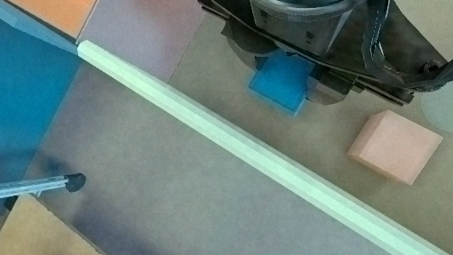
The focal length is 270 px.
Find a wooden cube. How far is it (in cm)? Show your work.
Location: (392, 155)
Edge pixels: (379, 173), (409, 119)
Apparent size = sqrt((409 - 379)^2 + (173 - 119)^2) = 62 px
True size ≈ 3.4 cm
Distance = focal length * true size / apparent size = 270 * 3.4 / 62 = 14.8 cm
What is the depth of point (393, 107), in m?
0.170
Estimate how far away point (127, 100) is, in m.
0.720
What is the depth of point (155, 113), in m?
0.699
